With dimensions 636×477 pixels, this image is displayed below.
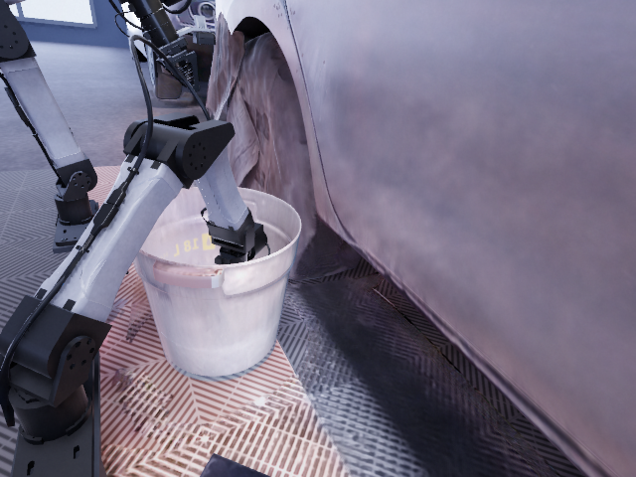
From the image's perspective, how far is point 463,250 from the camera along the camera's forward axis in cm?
45.1

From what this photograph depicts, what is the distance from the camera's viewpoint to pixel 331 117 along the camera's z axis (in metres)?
0.660

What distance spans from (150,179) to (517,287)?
17.39 inches

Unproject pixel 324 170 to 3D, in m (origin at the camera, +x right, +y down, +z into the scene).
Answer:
(0.013, -0.137, 0.719)

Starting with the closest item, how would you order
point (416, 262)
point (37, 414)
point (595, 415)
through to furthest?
point (595, 415) → point (37, 414) → point (416, 262)

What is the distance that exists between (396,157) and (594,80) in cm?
26.3

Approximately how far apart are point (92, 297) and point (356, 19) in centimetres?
51.9

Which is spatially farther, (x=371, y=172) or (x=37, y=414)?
(x=371, y=172)

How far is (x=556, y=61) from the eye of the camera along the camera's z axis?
0.310 metres

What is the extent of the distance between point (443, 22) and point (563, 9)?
13.4cm

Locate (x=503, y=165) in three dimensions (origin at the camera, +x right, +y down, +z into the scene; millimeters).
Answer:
(196, -77, 378)

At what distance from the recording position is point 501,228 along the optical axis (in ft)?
1.304

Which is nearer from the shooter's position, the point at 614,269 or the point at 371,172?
the point at 614,269

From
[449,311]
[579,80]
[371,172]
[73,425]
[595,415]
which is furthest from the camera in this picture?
[371,172]

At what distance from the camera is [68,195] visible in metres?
0.740

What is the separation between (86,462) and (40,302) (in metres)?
0.178

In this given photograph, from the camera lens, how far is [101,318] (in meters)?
0.404

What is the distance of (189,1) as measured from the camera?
28.52 inches

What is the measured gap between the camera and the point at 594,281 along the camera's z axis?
1.062ft

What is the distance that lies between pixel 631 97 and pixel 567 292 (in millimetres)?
176

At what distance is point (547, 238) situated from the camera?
0.354 meters

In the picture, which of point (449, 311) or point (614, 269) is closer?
point (614, 269)

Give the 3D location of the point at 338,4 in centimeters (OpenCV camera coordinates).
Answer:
(3.3, -37.4, 57.2)
